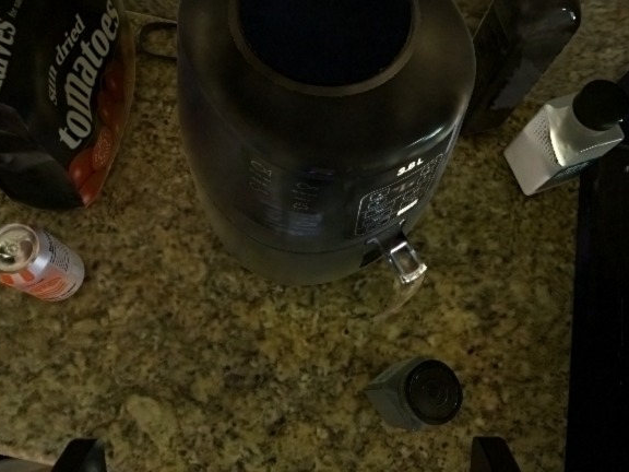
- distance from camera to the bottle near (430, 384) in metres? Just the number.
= 0.459
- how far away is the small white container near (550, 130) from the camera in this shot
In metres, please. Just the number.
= 0.612
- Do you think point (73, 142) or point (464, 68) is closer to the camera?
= point (464, 68)
